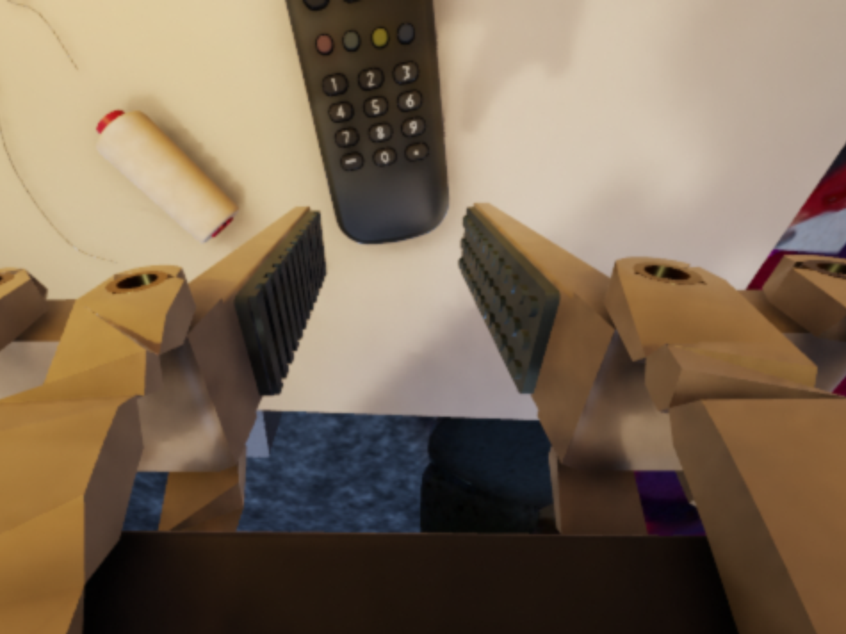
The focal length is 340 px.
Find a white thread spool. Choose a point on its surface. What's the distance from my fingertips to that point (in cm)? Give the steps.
Where the fingertips would meet: at (391, 239), depth ≈ 9.8 cm
White thread spool: at (195, 211), depth ≈ 14.9 cm
Forward = object depth − fingertip depth = 14.9 − 9.8 = 5.1 cm
Right of the fingertips ≈ -8.5 cm
Down from the fingertips ≈ -2.5 cm
Straight-line distance = √(forward² + right² + down²) = √(5.1² + (-8.5)² + (-2.5)²) = 10.2 cm
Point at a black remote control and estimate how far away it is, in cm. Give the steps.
Position in the image: (376, 187)
Opposite edges: (313, 123), (441, 113)
Span in the image = √((441 − 313)² + (123 − 113)²) = 128 px
True span ≈ 5.1 cm
Distance from the camera = focal length × true span ÷ span in the image = 340 × 5.1 ÷ 128 = 13.5 cm
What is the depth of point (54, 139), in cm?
15.6
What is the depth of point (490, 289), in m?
0.07
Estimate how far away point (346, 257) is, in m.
0.19
